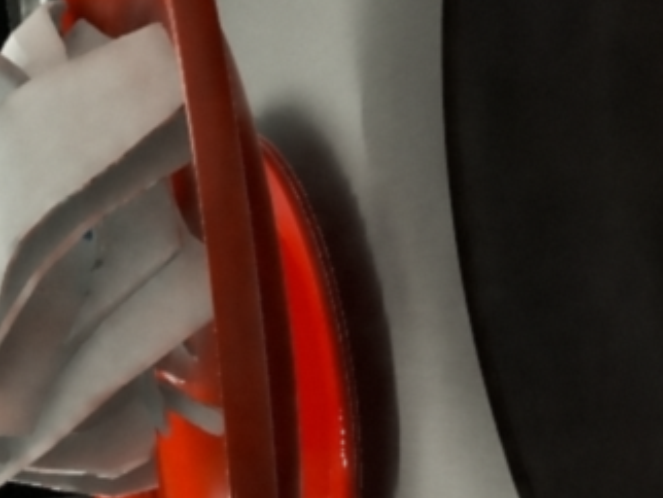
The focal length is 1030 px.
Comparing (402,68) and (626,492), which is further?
(402,68)

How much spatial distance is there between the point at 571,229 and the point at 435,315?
0.15 meters

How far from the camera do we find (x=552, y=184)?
0.817 ft

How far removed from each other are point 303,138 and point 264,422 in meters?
0.40

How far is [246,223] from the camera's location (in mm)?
123

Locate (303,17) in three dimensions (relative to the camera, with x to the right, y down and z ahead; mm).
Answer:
(-13, -110, 495)

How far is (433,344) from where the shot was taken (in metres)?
0.40

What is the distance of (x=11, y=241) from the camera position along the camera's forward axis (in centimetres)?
17.8

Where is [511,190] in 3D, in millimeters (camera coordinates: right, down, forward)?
(43, -14, 248)

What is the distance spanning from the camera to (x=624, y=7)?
24.3cm

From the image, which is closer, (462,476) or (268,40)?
(462,476)

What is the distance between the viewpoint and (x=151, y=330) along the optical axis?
186mm

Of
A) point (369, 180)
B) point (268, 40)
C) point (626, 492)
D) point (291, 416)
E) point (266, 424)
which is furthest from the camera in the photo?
point (268, 40)

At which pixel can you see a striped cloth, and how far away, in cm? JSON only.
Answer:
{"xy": [52, 305], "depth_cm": 20.5}

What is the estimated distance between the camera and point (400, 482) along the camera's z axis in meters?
0.44

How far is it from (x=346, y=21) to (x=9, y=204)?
0.28 metres

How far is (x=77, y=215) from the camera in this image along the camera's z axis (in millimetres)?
183

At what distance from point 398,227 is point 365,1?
94mm
